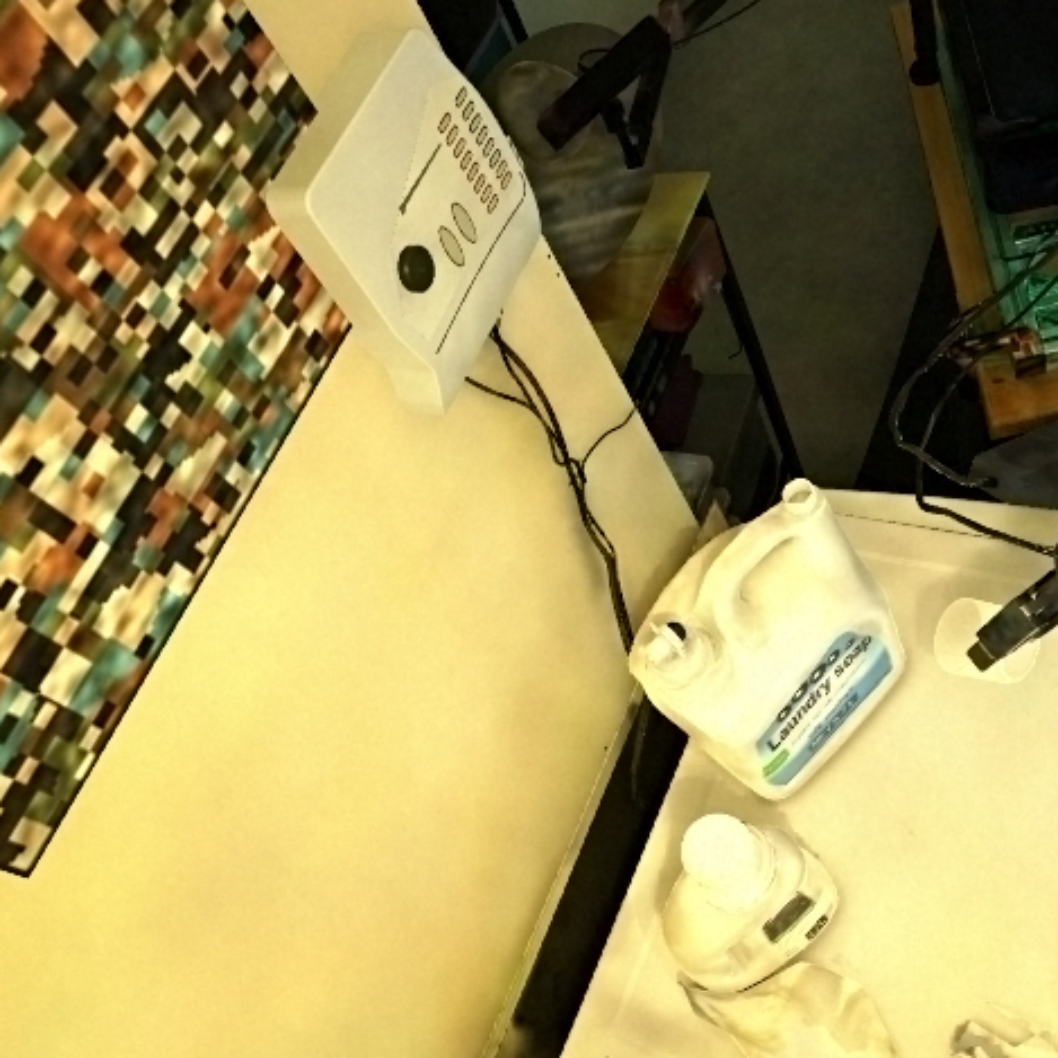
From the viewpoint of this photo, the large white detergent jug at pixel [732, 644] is 0.906 meters away.
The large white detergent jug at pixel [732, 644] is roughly 0.222 meters across.
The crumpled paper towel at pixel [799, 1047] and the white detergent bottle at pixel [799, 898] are 0.144 meters apart.
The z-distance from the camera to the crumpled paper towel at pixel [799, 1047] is 0.926 meters.
